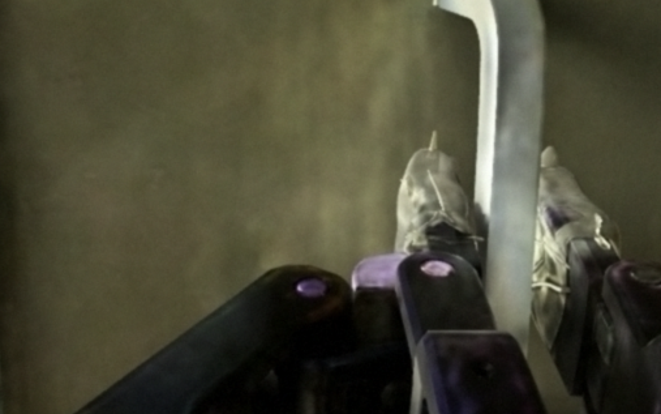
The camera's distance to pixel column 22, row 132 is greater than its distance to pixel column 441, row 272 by 3 cm.
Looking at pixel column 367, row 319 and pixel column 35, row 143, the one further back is pixel column 35, row 143.
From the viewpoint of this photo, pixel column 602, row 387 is 13 cm away.
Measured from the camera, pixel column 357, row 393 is 12 cm away.
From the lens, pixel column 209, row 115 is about 17 cm away.
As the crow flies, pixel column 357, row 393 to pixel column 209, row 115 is 7 cm.
